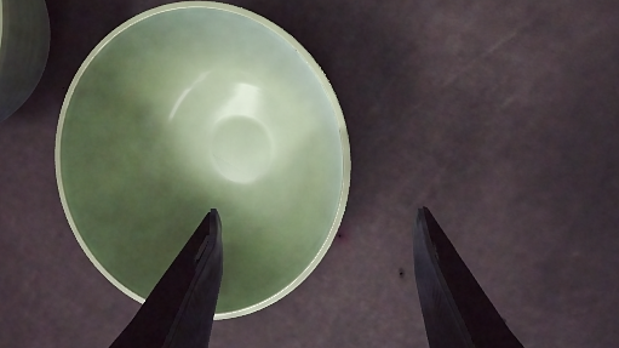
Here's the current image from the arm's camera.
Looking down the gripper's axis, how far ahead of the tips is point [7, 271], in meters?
about 0.06 meters

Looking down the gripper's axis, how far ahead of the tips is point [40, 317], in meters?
about 0.03 meters

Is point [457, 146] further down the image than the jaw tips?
no

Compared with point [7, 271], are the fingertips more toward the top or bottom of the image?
top

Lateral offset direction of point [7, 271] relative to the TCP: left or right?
left

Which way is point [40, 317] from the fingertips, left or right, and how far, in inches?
left 7 inches

